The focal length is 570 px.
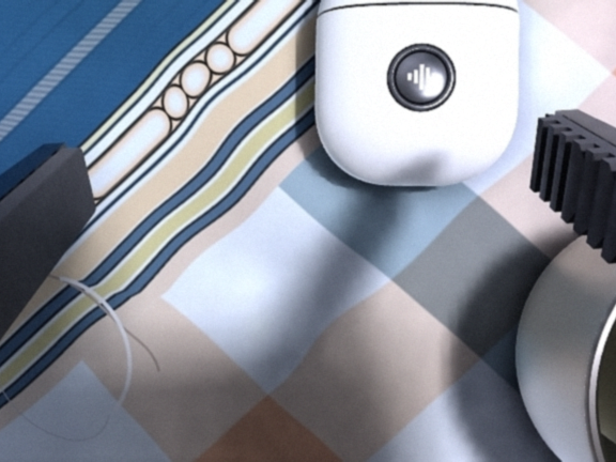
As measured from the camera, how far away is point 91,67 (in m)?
0.150

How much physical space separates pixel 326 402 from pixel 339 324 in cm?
2.1

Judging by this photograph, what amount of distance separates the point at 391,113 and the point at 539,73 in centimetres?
4.7

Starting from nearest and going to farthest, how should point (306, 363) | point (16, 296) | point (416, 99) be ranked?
point (16, 296) → point (416, 99) → point (306, 363)

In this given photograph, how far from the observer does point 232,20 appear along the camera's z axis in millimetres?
149

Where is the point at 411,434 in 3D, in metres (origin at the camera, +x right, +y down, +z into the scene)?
(0.026, 0.052, 0.147)

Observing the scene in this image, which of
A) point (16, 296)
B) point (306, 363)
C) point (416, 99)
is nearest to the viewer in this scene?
point (16, 296)

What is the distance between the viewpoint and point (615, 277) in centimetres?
11.1

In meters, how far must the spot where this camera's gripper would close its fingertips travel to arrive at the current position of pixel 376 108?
0.039

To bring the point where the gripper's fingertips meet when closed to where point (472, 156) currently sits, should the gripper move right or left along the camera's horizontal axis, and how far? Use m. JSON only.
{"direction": "right", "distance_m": 0.036}

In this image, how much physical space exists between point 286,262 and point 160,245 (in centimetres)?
3.3

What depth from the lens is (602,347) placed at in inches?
4.12

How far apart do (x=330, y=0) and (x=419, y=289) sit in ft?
0.241

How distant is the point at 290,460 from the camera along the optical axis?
0.148 meters

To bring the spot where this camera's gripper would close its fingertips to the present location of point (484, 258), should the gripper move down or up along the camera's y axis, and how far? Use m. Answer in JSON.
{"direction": "down", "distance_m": 0.018}

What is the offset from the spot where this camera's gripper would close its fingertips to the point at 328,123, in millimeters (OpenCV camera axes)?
(4, -14, 36)

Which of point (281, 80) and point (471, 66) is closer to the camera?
point (471, 66)

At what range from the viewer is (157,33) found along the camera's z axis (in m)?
0.150

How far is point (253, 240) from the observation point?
0.486 ft

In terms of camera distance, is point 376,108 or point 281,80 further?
point 281,80

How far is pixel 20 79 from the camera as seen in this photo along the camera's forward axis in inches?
5.94

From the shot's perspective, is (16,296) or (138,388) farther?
(138,388)

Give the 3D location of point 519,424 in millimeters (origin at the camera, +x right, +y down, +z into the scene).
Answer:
(54, 49, 146)

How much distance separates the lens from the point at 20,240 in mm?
70

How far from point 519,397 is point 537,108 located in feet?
0.241

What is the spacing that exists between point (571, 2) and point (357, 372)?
10.9 centimetres

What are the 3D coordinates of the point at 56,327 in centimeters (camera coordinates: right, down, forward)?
(-6.7, 2.6, 15.0)
